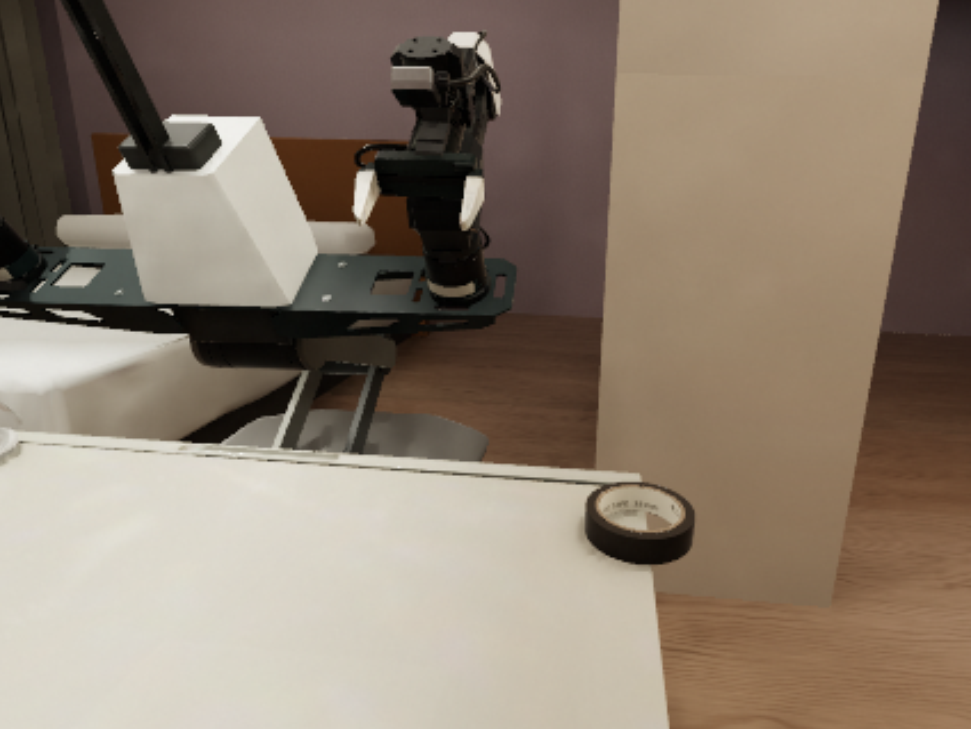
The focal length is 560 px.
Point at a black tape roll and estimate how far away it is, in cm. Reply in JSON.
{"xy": [643, 501], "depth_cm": 34.4}
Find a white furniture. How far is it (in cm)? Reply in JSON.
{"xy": [432, 467], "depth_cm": 39.2}
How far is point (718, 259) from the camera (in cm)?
100.9
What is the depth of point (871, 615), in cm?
113.9
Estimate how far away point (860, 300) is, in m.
1.00
